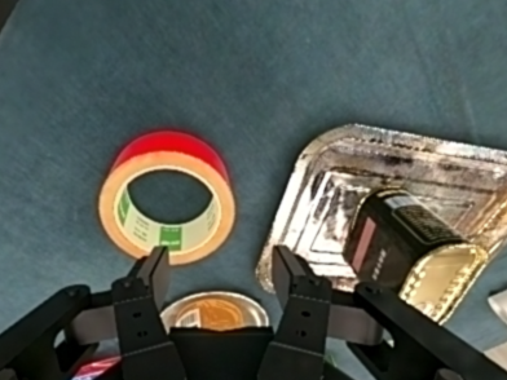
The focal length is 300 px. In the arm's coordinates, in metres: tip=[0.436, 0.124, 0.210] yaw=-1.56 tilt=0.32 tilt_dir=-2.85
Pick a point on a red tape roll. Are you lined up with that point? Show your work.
Red tape roll: at (197, 243)
Spot straight below the gripper: (205, 167)
Offset right in the image ≈ -0.013 m
Offset up in the image ≈ -0.051 m
Image right, in the arm's axes = (cos(yaw), sin(yaw)) = (cos(-1.56), sin(-1.56)) = (0.011, -1.000)
Image up, in the arm's axes = (-sin(yaw), cos(yaw)) = (1.000, 0.011)
Move = offset right · image right + offset up · image up = -0.013 · (0.011, -1.000) + (-0.051) · (1.000, 0.011) = (-0.051, 0.012) m
Goal = tip + move = (0.436, 0.124) + (-0.051, 0.012) = (0.385, 0.136) m
Distance to move = √((-0.051)² + 0.012²) = 0.052 m
Lined up (within 0.02 m)? 0.052 ≥ 0.02, so no
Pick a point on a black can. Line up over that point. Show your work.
Black can: at (436, 272)
Spot straight below the gripper: (205, 167)
Offset right in the image ≈ 0.164 m
Offset up in the image ≈ -0.056 m
Image right, in the arm's axes = (cos(yaw), sin(yaw)) = (cos(-1.56), sin(-1.56)) = (0.011, -1.000)
Image up, in the arm's axes = (-sin(yaw), cos(yaw)) = (1.000, 0.011)
Move = offset right · image right + offset up · image up = 0.164 · (0.011, -1.000) + (-0.056) · (1.000, 0.011) = (-0.054, -0.165) m
Goal = tip + move = (0.436, 0.124) + (-0.054, -0.165) = (0.382, -0.041) m
Distance to move = √((-0.054)² + (-0.165)²) = 0.174 m
Lined up already (within 0.02 m)? 0.174 ≥ 0.02, so no
